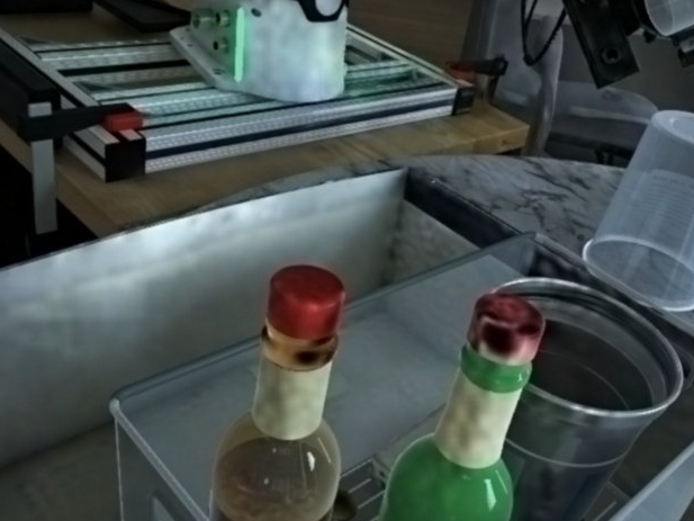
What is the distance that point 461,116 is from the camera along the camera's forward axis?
998 millimetres

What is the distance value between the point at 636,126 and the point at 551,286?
168.5 cm

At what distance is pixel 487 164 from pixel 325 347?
58.6 cm

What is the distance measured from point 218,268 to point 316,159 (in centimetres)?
39.9

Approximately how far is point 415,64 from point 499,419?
2.732 feet

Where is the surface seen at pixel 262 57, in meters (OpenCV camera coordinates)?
(-0.086, -0.213, 0.812)

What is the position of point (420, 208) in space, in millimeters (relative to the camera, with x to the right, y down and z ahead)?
(49, -34, 495)

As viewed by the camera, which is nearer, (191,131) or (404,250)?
(404,250)

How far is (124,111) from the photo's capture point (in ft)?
2.323

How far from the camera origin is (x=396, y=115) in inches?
36.19

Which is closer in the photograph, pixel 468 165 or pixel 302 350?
pixel 302 350

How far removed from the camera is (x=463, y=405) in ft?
0.856

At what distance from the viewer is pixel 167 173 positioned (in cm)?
73.4

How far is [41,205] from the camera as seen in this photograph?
706mm

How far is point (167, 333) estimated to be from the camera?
42.9 cm

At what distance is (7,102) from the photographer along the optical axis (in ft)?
2.425
